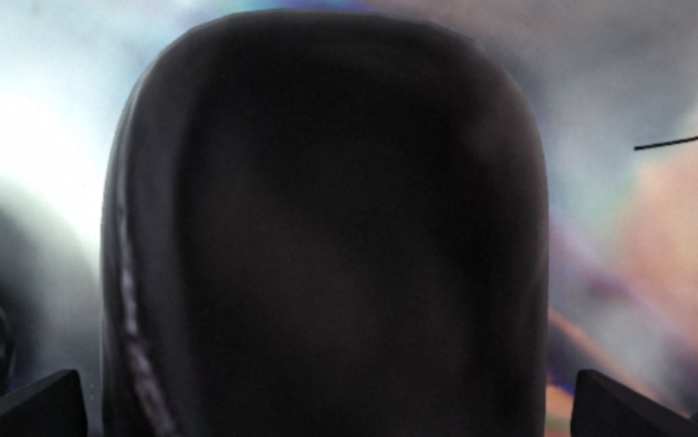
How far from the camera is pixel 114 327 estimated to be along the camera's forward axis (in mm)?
117

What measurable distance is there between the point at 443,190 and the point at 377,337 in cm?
2.5

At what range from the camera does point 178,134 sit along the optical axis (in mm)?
103

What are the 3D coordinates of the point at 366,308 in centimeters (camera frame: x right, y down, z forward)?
(0.3, 1.4, 10.8)

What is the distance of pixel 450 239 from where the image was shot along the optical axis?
107 millimetres

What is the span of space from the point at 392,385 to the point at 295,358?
0.64 inches

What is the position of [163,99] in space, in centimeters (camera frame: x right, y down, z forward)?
(-2.8, -1.8, 10.5)

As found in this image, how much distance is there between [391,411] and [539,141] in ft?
0.180

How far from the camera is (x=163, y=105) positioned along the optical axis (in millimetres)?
104

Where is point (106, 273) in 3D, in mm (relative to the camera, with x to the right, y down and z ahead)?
(-41, 9, 119)

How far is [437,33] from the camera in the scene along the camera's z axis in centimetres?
11.4

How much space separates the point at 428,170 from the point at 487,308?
0.086ft

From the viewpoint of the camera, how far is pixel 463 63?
4.28 inches

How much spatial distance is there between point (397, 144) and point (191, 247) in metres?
0.035

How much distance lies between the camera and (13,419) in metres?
0.103

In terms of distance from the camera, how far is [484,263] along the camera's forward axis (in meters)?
0.111

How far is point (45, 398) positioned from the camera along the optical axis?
11.2 cm
